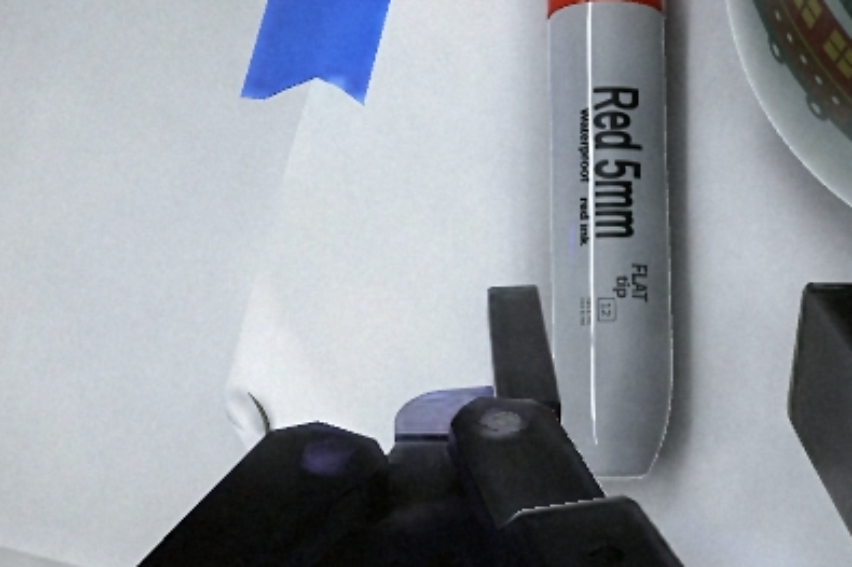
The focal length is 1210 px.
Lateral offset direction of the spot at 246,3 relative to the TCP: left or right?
left

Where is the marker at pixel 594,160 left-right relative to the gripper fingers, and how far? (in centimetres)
0.4 centimetres left

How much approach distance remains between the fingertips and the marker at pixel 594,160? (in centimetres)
5.5 centimetres

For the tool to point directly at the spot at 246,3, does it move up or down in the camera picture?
up

